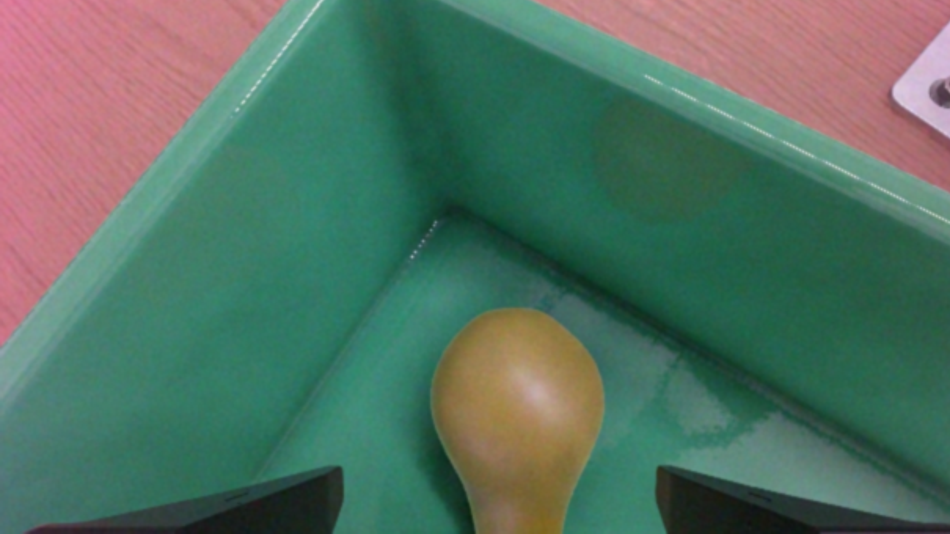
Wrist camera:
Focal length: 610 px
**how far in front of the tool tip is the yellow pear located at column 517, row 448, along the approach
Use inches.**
1.0 inches.

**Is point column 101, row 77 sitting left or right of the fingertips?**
Left.

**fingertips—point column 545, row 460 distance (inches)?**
1.3 inches.

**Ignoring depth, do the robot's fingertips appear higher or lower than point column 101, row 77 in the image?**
Lower.

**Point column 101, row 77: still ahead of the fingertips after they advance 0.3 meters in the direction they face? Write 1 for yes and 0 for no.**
0

